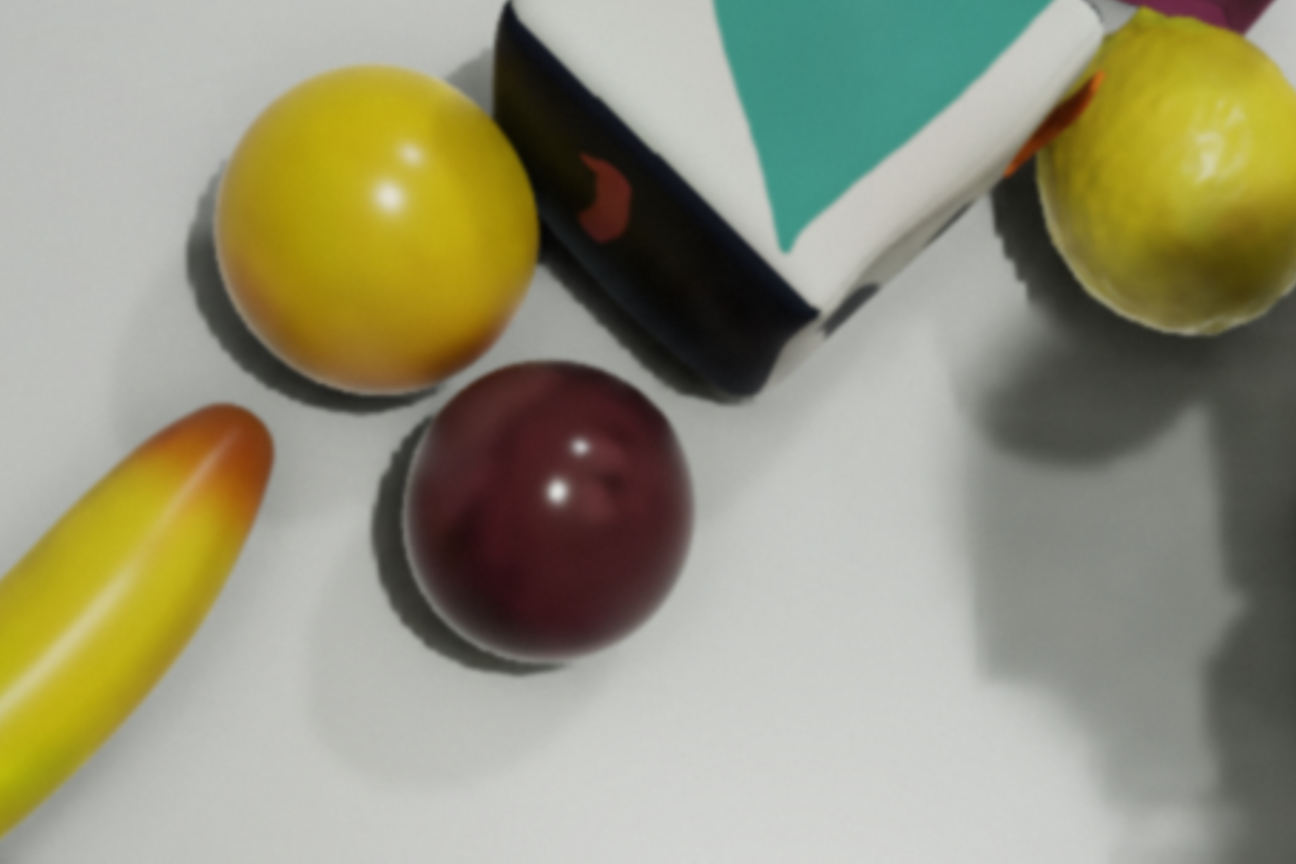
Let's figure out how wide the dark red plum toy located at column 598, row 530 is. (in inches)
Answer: 2.1 inches.
